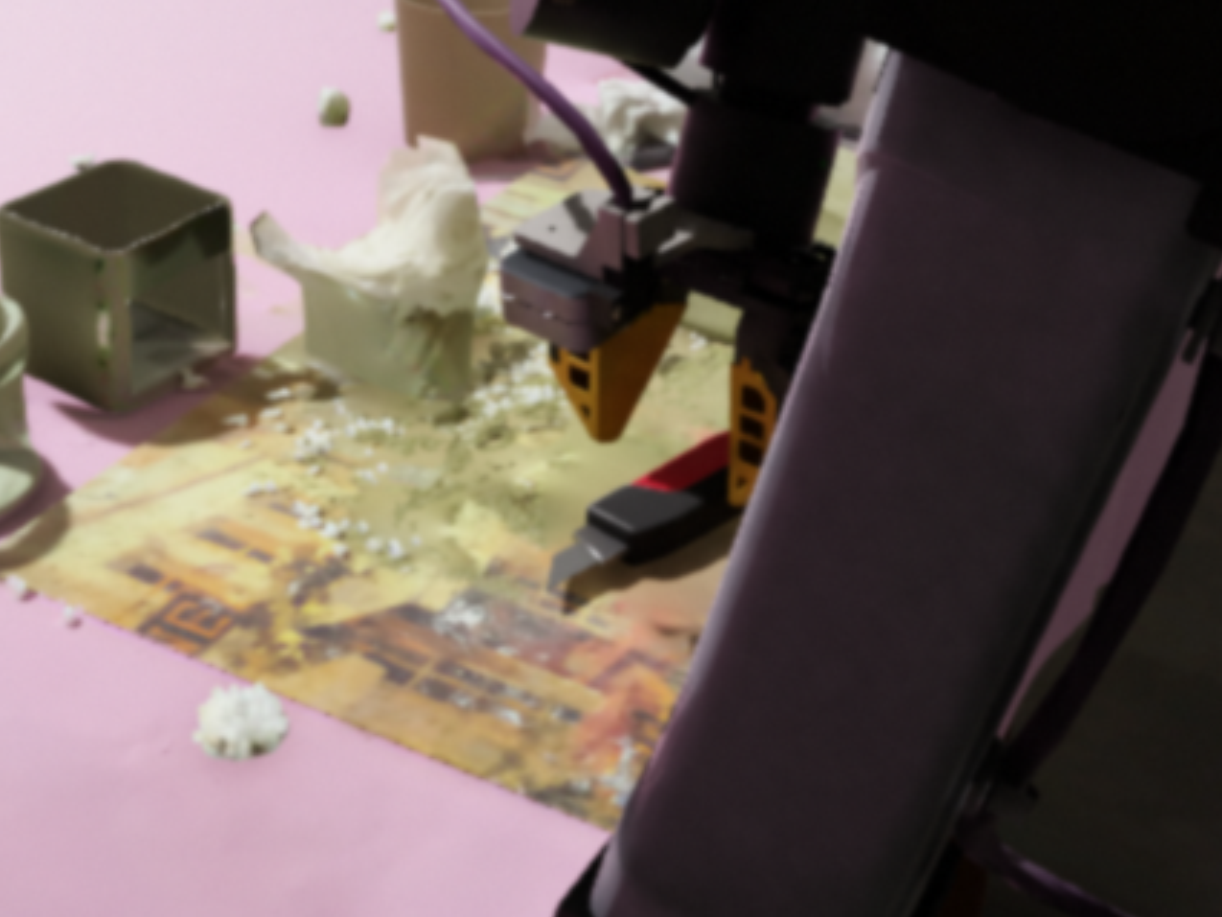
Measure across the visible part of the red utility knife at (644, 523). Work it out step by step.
Physical span ≈ 3.3 cm
Edge pixels: (624, 485), (663, 557)
Span in the image = √((663 - 624)² + (557 - 485)²) = 82 px
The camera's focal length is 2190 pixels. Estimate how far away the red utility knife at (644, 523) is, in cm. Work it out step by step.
Depth = focal length × physical span / span in the image = 2190 × 3.3 / 82 = 88.1 cm
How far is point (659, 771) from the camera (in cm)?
40.9
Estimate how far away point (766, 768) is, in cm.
39.4
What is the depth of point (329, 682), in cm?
75.2
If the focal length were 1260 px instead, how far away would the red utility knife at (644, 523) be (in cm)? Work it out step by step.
Depth = focal length × physical span / span in the image = 1260 × 3.3 / 82 = 50.7 cm
